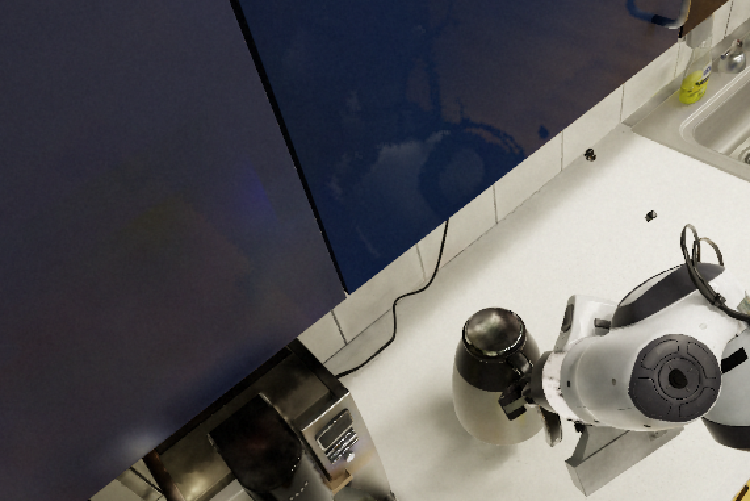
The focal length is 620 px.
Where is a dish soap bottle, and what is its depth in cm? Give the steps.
Pixel: (703, 59)
Edges: (689, 103), (703, 48)
Size in pixels = sqrt((703 - 689)**2 + (103 - 48)**2) = 57 px
Actual size ~ 12.1 cm
Depth = focal length * actual size / size in pixels = 620 * 12.1 / 57 = 131.6 cm
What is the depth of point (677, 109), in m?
1.401
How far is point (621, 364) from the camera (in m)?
0.496
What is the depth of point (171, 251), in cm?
36.3
